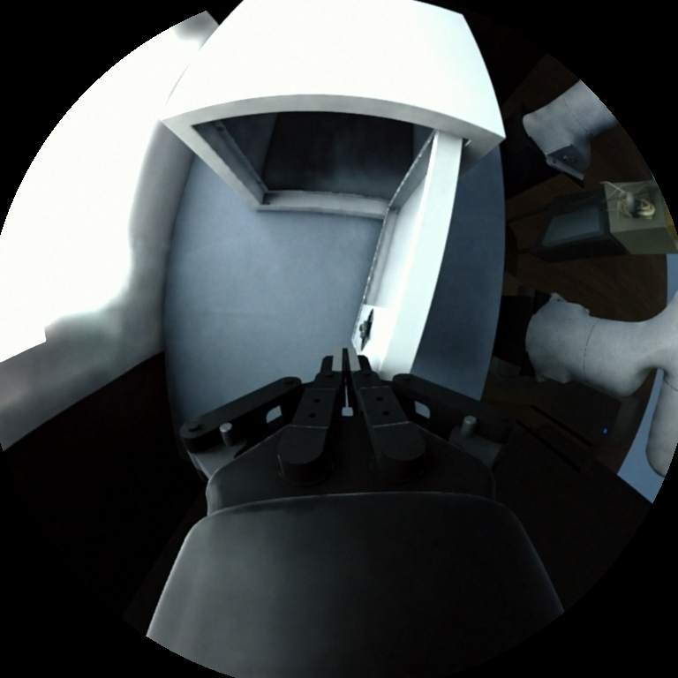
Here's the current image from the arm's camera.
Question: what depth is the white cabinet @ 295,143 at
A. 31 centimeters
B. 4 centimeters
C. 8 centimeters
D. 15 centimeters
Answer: A. 31 centimeters

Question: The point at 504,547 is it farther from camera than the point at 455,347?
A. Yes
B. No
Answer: B. No

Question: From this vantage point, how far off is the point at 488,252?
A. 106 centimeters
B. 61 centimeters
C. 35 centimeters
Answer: C. 35 centimeters

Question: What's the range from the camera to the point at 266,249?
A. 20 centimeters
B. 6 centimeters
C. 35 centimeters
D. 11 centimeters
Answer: C. 35 centimeters

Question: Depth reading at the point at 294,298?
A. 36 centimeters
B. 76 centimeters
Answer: A. 36 centimeters

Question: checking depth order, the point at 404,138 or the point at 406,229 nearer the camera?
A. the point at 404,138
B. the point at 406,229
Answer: B. the point at 406,229

